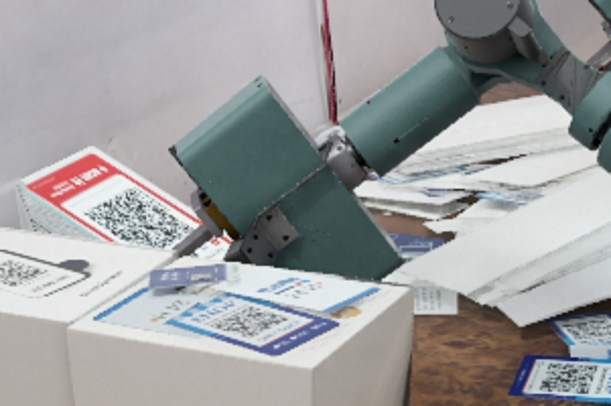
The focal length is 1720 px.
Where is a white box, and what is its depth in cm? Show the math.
Pixel: (141, 400)
Opposite edges: (73, 395), (410, 395)
Apparent span = 410 - 73 = 337 px
Physical span ≈ 19.9 cm
Depth = focal length * physical span / apparent span = 1720 * 19.9 / 337 = 101.6 cm
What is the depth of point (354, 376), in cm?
95.4
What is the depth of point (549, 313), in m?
1.359
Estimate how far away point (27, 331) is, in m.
1.012
